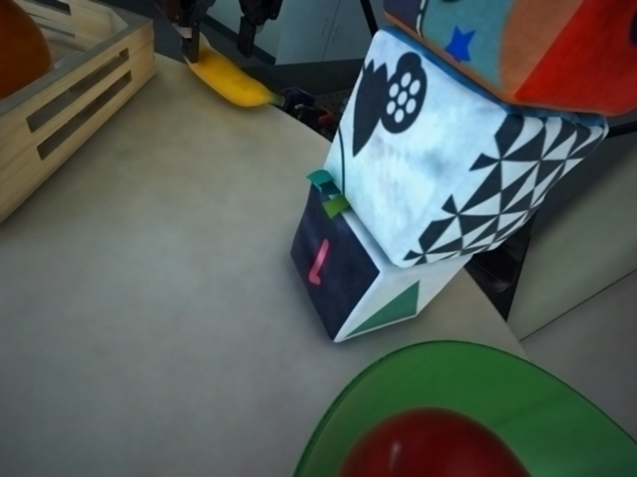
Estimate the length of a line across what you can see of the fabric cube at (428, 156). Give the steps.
Real size ≈ 10.2 cm
Edges: (342, 115), (537, 208)
Size in the image = √((537 - 342)² + (208 - 115)²) = 216 px
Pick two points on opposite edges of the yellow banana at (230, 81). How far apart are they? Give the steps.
Real size ≈ 3.5 cm
Edges: (221, 94), (240, 69)
Size in the image = √((240 - 221)² + (94 - 69)²) = 31 px
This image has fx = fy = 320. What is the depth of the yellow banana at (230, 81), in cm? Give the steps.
Depth = focal length · real size / size in the image = 320 · 3.5 / 31 = 36.1 cm
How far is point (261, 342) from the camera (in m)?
0.190
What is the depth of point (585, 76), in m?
0.092
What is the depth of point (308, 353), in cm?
19.4
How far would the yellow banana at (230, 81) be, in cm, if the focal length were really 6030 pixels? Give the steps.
Depth = focal length · real size / size in the image = 6030 · 3.5 / 31 = 680.8 cm
